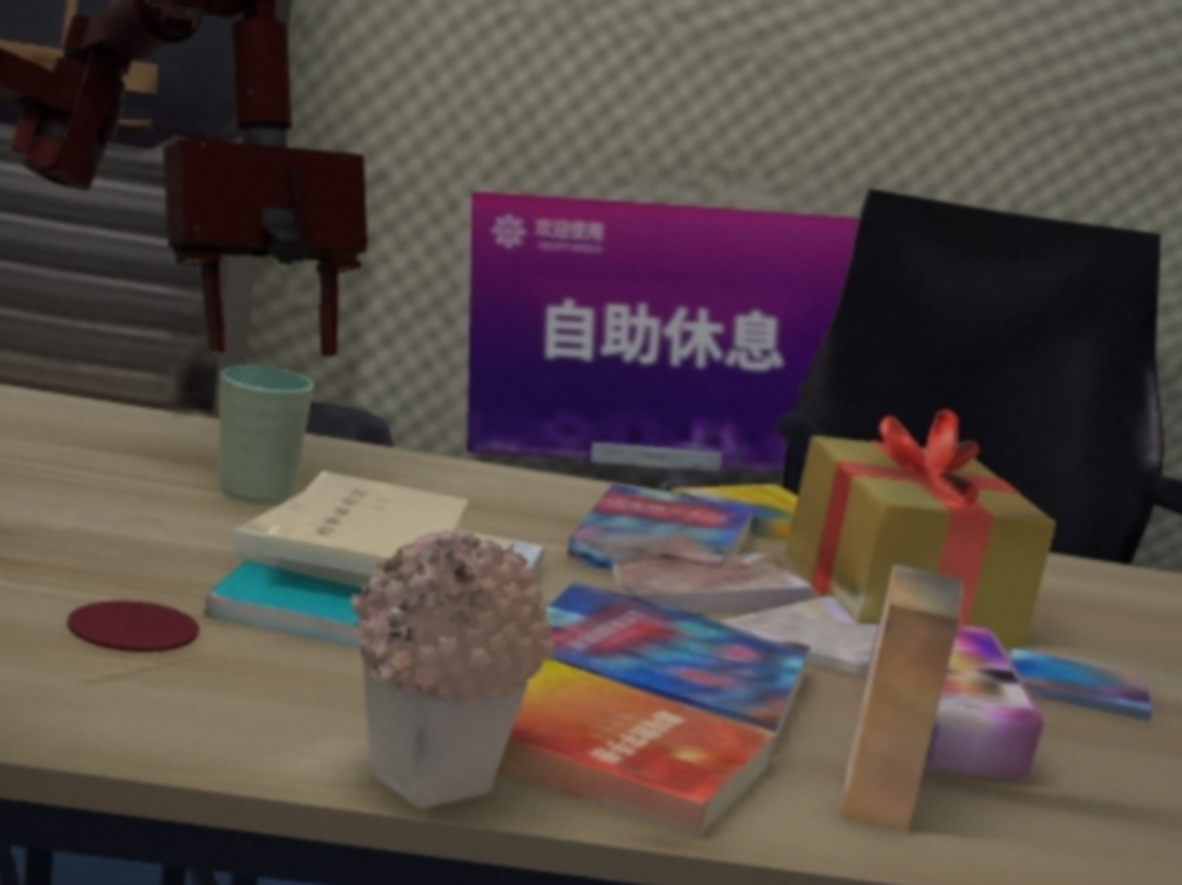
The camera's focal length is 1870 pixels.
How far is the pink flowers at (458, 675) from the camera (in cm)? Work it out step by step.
Real span: about 17.0 cm
Edges: (442, 531), (472, 795)
Span in the image = sqrt((472 - 442)^2 + (795 - 531)^2) = 266 px
Depth = focal length * real span / span in the image = 1870 * 17.0 / 266 = 119.5 cm
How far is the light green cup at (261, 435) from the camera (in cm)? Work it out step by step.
Real span: about 7.0 cm
Edges: (219, 430), (302, 440)
Span in the image = sqrt((302 - 219)^2 + (440 - 430)^2) = 84 px
Depth = focal length * real span / span in the image = 1870 * 7.0 / 84 = 155.8 cm
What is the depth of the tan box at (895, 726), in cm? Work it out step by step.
Real span: about 17.2 cm
Edges: (873, 825), (930, 573)
Span in the image = sqrt((930 - 873)^2 + (825 - 573)^2) = 258 px
Depth = focal length * real span / span in the image = 1870 * 17.2 / 258 = 124.7 cm
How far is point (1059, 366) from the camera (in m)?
2.619
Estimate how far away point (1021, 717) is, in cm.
132.9
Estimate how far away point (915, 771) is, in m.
1.222
